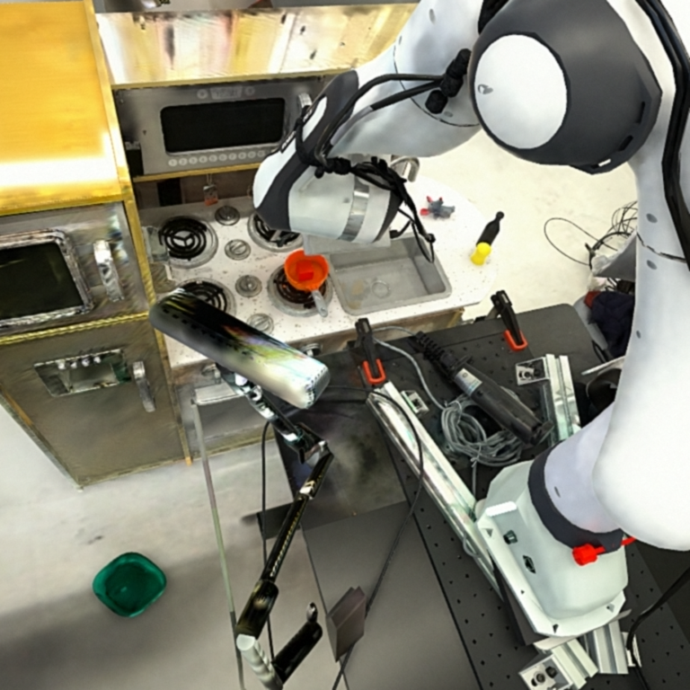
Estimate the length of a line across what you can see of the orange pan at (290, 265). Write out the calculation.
True size ≈ 7.2 cm
Edge pixels: (303, 290), (328, 266)
Size in pixels = √((328 − 303)² + (290 − 266)²) = 35 px
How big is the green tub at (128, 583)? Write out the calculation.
True size ≈ 13.7 cm
Edge pixels: (109, 563), (150, 604)
Size in pixels = √((150 − 109)² + (604 − 563)²) = 58 px
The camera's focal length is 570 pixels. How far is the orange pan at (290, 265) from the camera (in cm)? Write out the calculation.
Distance = focal length × true size ÷ size in pixels = 570 × 7.2 ÷ 35 = 117.3 cm
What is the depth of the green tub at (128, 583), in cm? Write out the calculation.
Distance = focal length × true size ÷ size in pixels = 570 × 13.7 ÷ 58 = 134.6 cm
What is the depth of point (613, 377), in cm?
81.6
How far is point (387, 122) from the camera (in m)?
0.519
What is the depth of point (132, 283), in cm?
81.8
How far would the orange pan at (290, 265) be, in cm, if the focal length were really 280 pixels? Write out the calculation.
Distance = focal length × true size ÷ size in pixels = 280 × 7.2 ÷ 35 = 57.6 cm
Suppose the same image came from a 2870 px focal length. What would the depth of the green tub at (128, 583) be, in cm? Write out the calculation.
Distance = focal length × true size ÷ size in pixels = 2870 × 13.7 ÷ 58 = 677.9 cm
